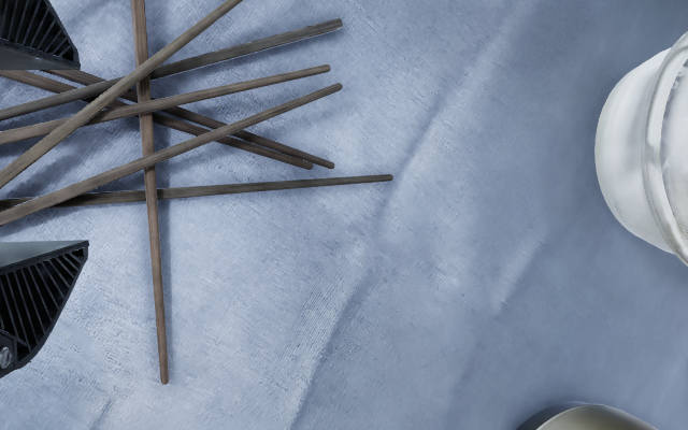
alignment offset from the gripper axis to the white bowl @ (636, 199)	right: 27.6 centimeters and down: 2.5 centimeters
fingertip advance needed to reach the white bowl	26.9 centimeters
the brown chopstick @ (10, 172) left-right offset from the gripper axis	left: 7.5 centimeters
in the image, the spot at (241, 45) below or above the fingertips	above
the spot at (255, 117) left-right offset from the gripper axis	right: 3.1 centimeters
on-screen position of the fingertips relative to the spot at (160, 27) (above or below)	below
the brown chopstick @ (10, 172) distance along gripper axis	11.1 centimeters
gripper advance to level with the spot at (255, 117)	16.5 centimeters
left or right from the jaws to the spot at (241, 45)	right
